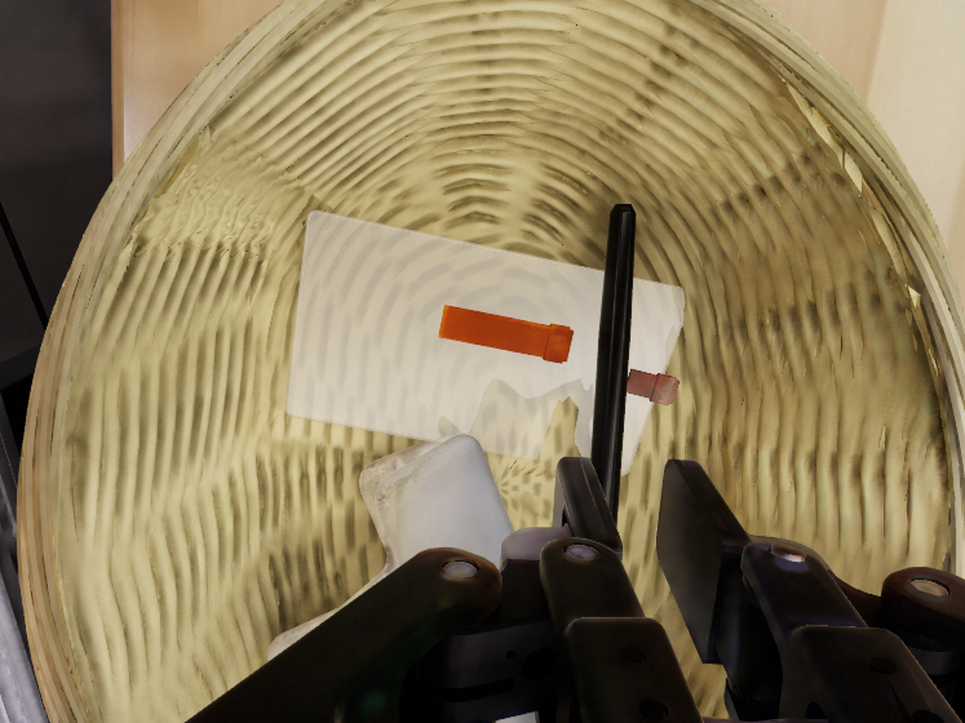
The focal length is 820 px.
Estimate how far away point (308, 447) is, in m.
0.203
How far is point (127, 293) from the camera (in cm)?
14.6
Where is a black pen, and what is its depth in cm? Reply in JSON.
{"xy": [609, 452], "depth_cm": 18.9}
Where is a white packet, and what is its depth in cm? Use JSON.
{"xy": [371, 298], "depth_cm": 18.9}
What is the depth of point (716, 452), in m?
0.197
